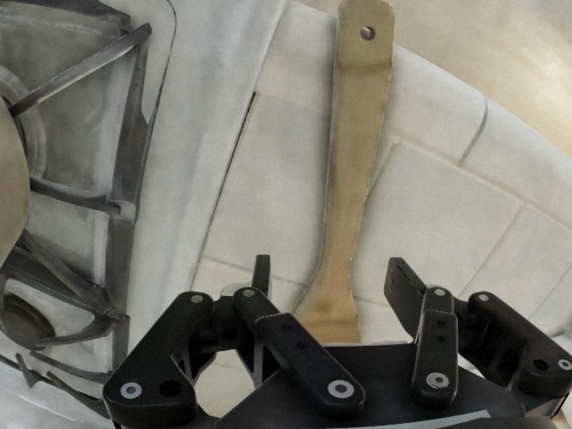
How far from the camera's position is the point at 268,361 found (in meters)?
0.098

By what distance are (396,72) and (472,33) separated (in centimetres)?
110.7

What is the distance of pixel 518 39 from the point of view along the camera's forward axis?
0.910 m

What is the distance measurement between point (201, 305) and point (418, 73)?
14.7 cm

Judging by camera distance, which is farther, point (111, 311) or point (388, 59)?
point (111, 311)

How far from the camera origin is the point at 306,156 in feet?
0.575

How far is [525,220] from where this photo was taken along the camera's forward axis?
20.0 centimetres

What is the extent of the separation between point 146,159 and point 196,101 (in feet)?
0.149

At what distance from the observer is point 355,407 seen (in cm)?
6.5

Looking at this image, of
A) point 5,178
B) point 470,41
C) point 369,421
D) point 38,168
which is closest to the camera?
point 369,421

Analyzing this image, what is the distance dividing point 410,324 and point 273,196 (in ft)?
0.324

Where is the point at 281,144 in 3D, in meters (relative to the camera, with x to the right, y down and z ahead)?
(-0.002, -0.036, 0.172)

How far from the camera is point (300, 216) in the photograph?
19.3cm

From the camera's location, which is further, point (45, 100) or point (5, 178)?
point (45, 100)

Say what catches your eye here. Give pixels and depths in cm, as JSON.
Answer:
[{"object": "wooden utensil", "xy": [360, 133], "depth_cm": 16.1}, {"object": "saucepan", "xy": [1, 194], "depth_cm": 12.3}, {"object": "burner grate", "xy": [21, 260], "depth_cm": 21.8}]

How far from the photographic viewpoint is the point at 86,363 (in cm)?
32.4

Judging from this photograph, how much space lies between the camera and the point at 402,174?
182mm

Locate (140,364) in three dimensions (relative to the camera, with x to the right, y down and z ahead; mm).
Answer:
(-38, 40, 77)
